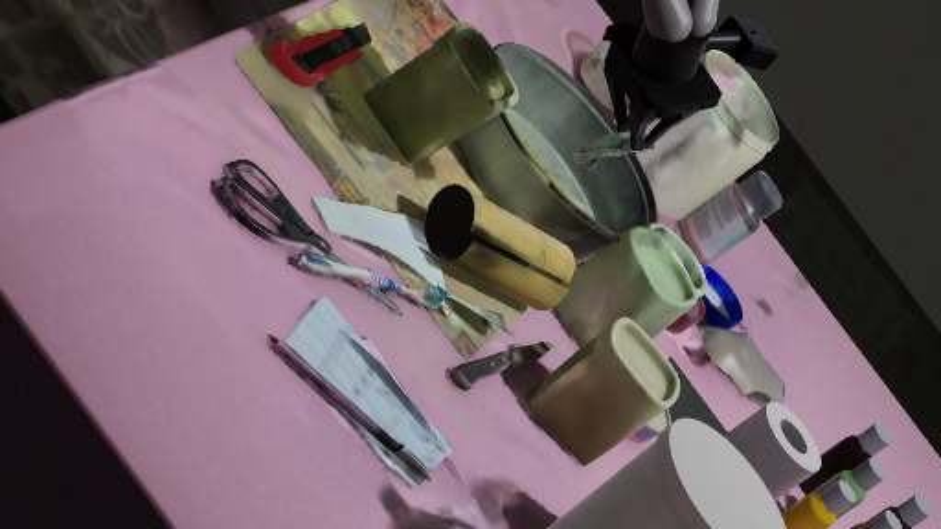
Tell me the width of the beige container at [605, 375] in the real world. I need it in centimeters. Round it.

12

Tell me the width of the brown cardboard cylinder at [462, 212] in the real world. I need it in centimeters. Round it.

7

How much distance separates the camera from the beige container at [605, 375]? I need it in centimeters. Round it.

304

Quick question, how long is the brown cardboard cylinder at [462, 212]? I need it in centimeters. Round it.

15

